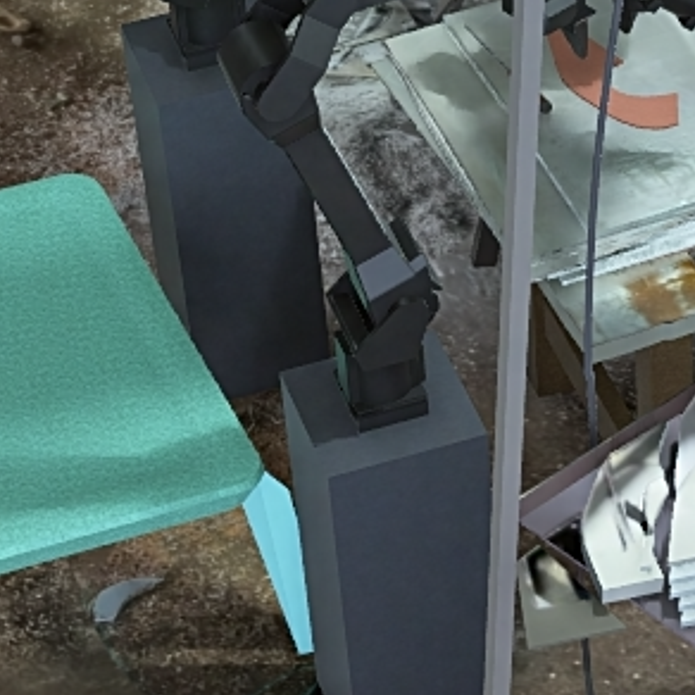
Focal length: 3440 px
Q: How far into the scene is pixel <315, 420>, counting from the camera? Give it in meters. Return JSON.
A: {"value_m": 2.89}
Q: what is distance between pixel <370, 434> and pixel <86, 203>
Give it in meters. Return JSON.
A: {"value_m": 0.51}
Q: Report the depth value at pixel <341, 562>. Give it in meters. Return JSON.
A: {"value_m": 2.90}
Q: If you stretched a string from pixel <117, 443> straight to pixel <291, 44>, how long would it be? Give it in meters. Return JSON.
A: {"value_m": 0.54}
Q: Camera distance of pixel <117, 443>? Give it in meters. Return JSON.
A: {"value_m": 3.00}
Q: Distance from camera to pixel <86, 203>: does it exceed 2 m? Return JSON.
A: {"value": true}
Q: Give an estimate of the distance between pixel <341, 562> and pixel <608, 346>. Give it in meters. Return JSON.
A: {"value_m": 0.29}
